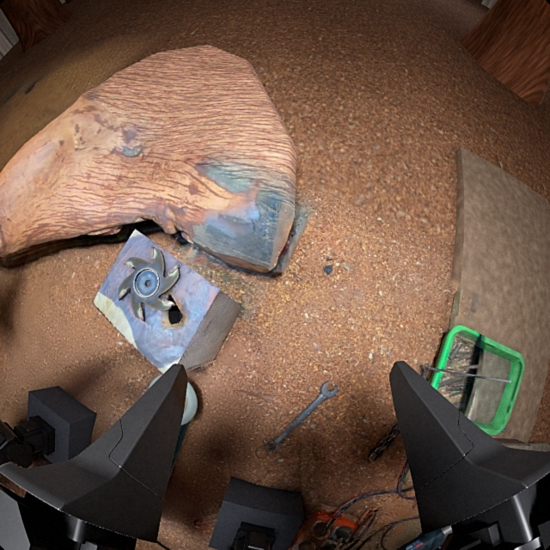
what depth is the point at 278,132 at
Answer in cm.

37.1 cm.

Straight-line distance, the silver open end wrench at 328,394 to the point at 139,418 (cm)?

43.5 cm.

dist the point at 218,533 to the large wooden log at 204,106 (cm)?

77.9 cm.

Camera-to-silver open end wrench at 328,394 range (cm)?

44.2 cm.

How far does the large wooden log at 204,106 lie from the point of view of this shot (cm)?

41.3 cm.

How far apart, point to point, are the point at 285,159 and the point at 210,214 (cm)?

13.2 cm.

